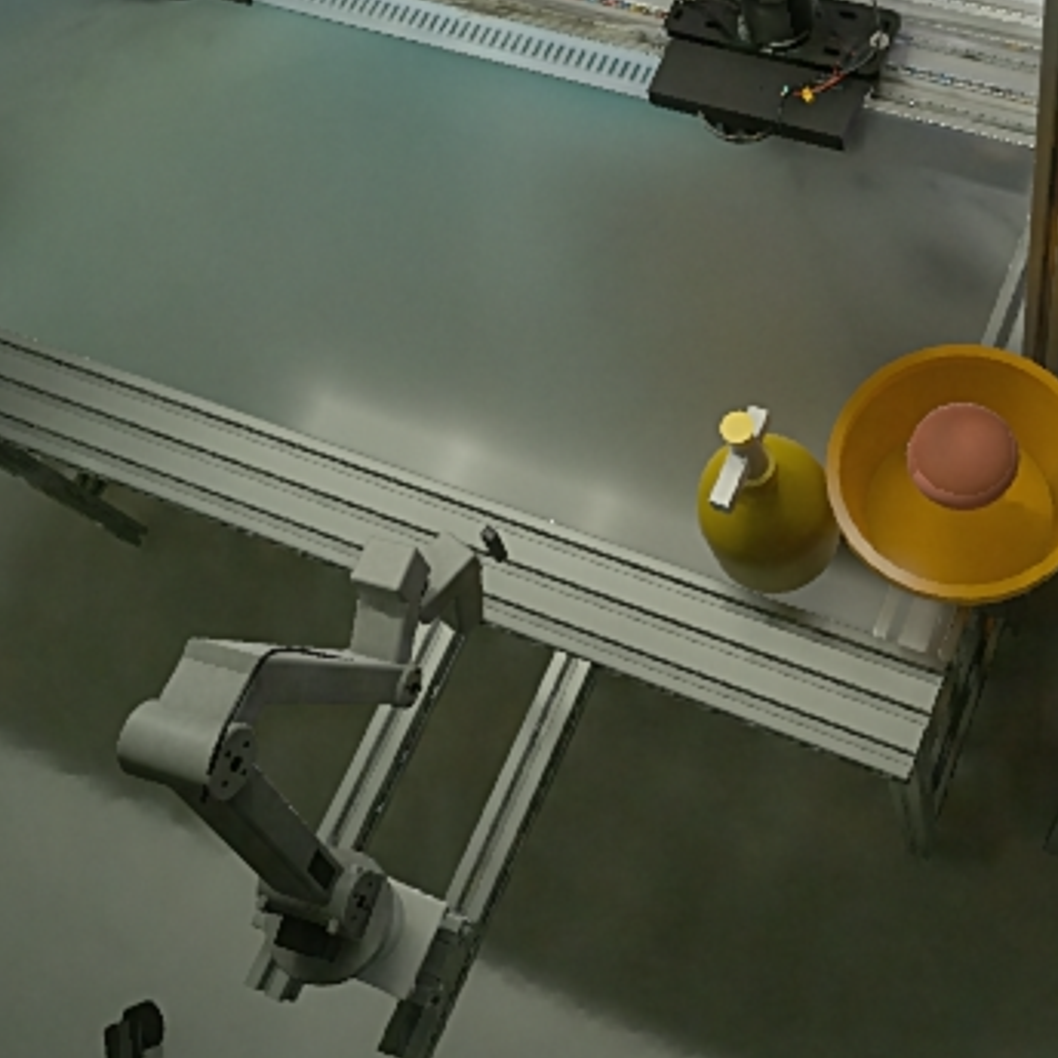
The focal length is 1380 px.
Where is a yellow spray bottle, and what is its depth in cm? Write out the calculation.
Location: (758, 536)
Edge pixels: (713, 554), (811, 456)
Apparent span = √((811 - 713)² + (554 - 456)²) = 139 px
Actual span ≈ 9.6 cm
Distance = focal length × actual span / apparent span = 1380 × 9.6 / 139 = 95.3 cm
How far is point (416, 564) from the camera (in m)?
0.844
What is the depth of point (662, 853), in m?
1.701
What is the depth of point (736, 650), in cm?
101.0
